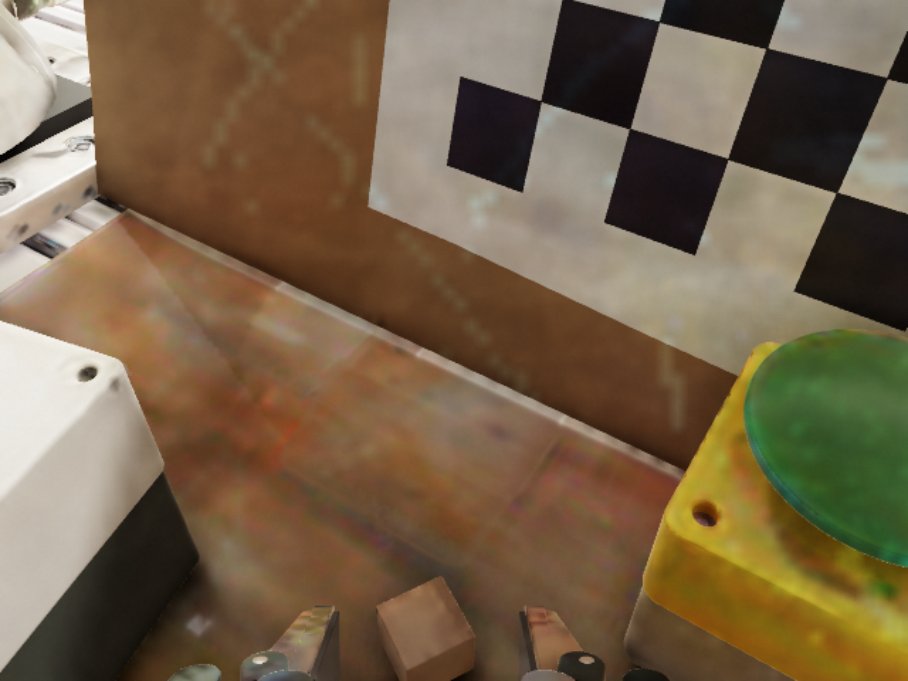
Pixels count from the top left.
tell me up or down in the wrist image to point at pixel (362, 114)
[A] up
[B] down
A
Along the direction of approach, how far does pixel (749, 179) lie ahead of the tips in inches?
0.9 inches
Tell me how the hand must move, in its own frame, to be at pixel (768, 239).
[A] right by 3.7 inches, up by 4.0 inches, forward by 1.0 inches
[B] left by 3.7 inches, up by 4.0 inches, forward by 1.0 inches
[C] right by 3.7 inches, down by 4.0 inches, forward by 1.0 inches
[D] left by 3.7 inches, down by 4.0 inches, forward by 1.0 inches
A
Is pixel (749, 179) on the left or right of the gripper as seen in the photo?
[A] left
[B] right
B
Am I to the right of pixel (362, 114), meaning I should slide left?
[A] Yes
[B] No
A
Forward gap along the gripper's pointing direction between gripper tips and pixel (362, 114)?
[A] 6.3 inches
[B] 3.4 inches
B
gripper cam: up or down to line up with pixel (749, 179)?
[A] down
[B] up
B
